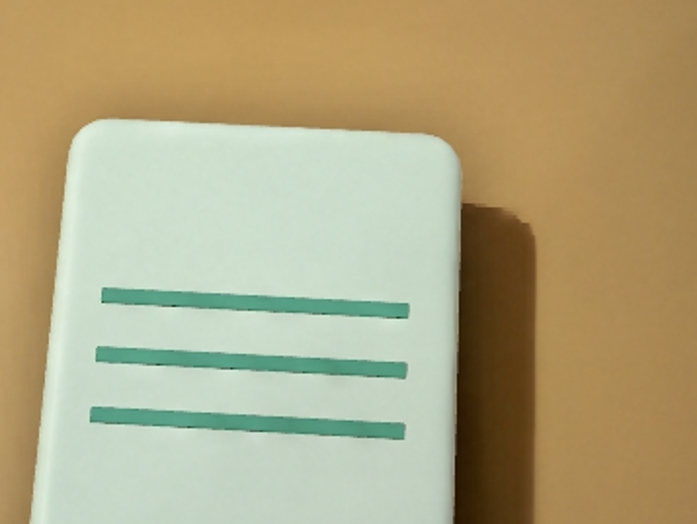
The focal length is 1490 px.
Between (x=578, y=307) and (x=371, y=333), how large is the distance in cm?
3.2

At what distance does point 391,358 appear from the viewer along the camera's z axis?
146mm

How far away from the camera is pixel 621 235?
17.1 cm

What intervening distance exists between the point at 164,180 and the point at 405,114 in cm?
3.6

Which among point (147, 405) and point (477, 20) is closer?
point (147, 405)

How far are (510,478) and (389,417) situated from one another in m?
0.024

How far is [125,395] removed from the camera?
14.4 cm

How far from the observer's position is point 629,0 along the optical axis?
0.590 ft

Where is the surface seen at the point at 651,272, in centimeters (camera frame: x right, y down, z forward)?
(3.4, 0.1, 17.0)

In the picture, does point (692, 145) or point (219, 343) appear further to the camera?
point (692, 145)

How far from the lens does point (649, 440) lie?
0.164 m

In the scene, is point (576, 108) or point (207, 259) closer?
point (207, 259)

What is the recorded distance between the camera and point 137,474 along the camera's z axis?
0.465ft

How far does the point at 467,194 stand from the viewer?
17.2cm

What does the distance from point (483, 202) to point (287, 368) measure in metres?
0.038

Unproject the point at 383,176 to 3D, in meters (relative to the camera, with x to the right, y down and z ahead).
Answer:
(0.004, -0.009, 0.152)

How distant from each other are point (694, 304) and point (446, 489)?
1.69 inches

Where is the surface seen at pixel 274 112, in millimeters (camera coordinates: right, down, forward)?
(-9, -17, 174)

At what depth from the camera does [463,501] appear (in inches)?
6.35

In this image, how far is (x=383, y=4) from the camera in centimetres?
17.9

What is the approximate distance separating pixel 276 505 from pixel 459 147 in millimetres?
52
